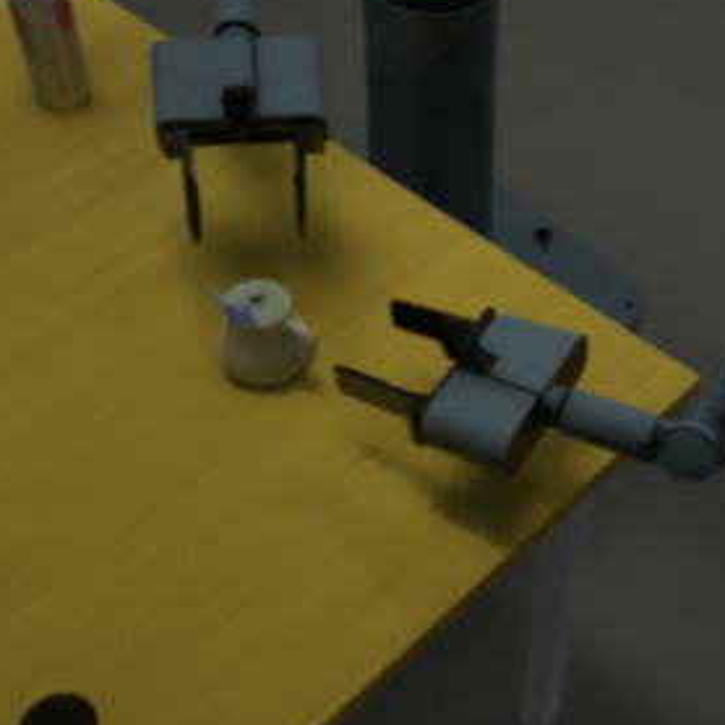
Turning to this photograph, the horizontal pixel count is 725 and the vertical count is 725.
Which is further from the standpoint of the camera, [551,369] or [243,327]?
[243,327]

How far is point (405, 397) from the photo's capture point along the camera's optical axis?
42.78 inches

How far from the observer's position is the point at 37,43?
1.457m

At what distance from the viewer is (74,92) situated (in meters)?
1.508

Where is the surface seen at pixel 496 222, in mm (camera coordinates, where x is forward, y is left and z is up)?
(1990, -211, 218)

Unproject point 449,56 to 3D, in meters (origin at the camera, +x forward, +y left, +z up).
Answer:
(1.510, -0.104, 0.355)

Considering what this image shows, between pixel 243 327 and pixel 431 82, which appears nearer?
pixel 243 327

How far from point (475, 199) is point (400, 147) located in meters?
0.133

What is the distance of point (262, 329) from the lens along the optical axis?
1183 millimetres

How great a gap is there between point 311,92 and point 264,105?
0.147 ft

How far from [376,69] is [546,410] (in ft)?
2.165

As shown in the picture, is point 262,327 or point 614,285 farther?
point 614,285

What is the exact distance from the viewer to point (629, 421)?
1.020 m

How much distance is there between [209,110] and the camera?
1.199 metres

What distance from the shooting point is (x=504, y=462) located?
40.42 inches

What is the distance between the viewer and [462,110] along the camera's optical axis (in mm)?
1571

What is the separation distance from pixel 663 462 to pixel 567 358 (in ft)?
0.423
